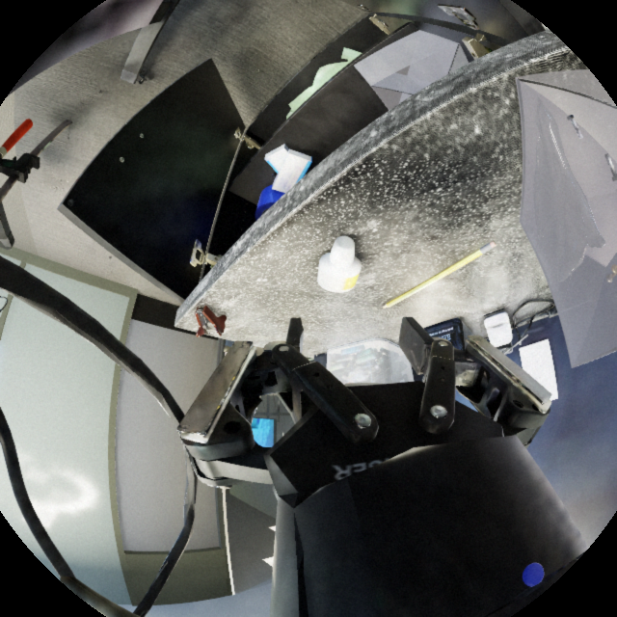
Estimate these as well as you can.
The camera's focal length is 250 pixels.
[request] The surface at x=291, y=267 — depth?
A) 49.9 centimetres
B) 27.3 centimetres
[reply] B
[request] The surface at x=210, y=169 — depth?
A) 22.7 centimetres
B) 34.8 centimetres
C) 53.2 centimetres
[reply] C
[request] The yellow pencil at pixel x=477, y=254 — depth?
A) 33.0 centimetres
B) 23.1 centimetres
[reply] B
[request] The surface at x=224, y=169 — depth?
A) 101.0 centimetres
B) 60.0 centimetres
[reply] B
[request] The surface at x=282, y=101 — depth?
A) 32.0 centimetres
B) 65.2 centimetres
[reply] B
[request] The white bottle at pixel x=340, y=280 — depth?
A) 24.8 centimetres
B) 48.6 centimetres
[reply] A
